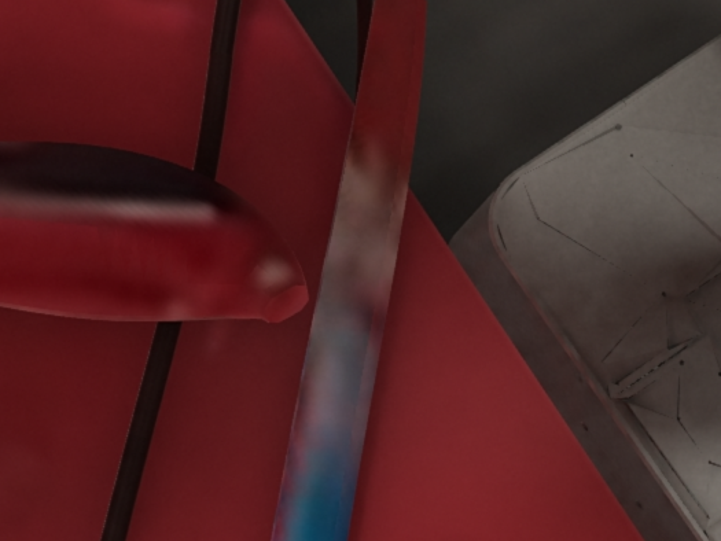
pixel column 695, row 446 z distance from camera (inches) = 26.3
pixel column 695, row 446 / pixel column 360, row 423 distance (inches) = 23.3
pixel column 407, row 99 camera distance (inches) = 6.1
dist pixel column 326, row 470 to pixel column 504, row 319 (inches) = 25.0
